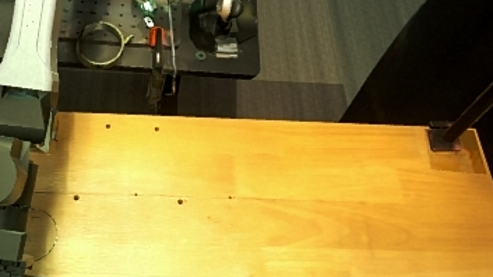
Q1. Do you know how wide the tape roll seen at 99,66 is in m? Roughly is fine. Answer in a sentence.
A1. The breadth of the tape roll seen at 99,66 is about 0.09m.

Q2. I want to know how far the tape roll seen at 99,66 is from the camera. In m, please. Roughly is fine. Answer in a sentence.
A2. The distance from the camera to the tape roll seen at 99,66 is 1.00m.

